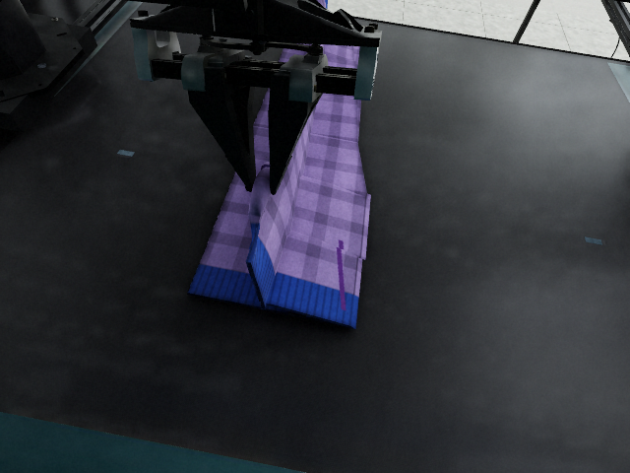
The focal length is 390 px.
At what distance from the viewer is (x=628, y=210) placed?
0.47 meters

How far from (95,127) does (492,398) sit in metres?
0.53

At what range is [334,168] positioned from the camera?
18.20 inches

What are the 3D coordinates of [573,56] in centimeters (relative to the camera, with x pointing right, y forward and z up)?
(43.6, 65.8, 30.3)

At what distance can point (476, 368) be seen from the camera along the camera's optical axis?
35.3cm

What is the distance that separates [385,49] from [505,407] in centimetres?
53.9

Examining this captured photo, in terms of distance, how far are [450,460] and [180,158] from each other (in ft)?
1.36

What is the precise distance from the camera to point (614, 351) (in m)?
0.37

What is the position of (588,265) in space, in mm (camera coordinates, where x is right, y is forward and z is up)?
(297, 424, -32)

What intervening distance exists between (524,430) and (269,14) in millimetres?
365

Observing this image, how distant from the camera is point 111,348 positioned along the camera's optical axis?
1.118 ft

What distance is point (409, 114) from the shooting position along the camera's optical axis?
1.785 feet

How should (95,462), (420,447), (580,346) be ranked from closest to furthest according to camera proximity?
(95,462), (420,447), (580,346)

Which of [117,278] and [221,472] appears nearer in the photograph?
[221,472]

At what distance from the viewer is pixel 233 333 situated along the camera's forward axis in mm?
355

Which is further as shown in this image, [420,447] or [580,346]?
[580,346]

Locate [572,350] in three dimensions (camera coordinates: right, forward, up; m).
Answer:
(0.244, 0.369, -0.108)

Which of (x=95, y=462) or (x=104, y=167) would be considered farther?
(x=104, y=167)

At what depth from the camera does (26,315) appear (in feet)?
1.15

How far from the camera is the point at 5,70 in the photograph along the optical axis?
0.45 m

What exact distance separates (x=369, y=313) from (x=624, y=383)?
0.24 metres

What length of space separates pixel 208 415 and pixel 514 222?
1.247 ft

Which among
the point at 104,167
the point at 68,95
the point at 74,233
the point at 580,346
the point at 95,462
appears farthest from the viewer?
the point at 68,95
